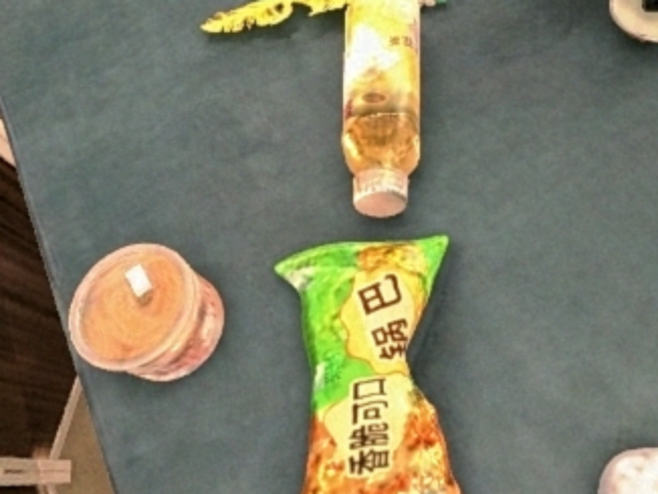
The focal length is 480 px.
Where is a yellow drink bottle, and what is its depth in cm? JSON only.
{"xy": [378, 69], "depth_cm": 35.6}
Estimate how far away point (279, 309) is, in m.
0.35
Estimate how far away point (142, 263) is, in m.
0.33
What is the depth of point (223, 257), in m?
0.38
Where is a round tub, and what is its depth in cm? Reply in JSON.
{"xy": [210, 327], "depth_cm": 33.6}
